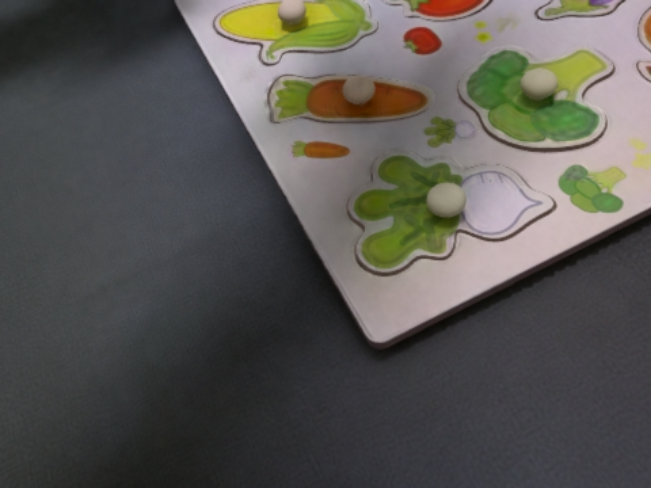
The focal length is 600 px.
farther from camera: the white vegetable puzzle board at <640, 159> than the spot at <335, 476>? Write 1 for yes and 0 for no. Answer: 1
How much more remote from the camera is the spot at <113, 57> than the spot at <464, 336> (inches)? Digits only. Answer: 4.4
Please give distance of the white vegetable puzzle board at <640, 159> from the spot at <464, 336>. [inches] Digits only. Answer: 3.7
Quick sanity check: the spot at <410, 172> more than 5 inches out from the camera? Write 1 for yes and 0 for no. Answer: 1
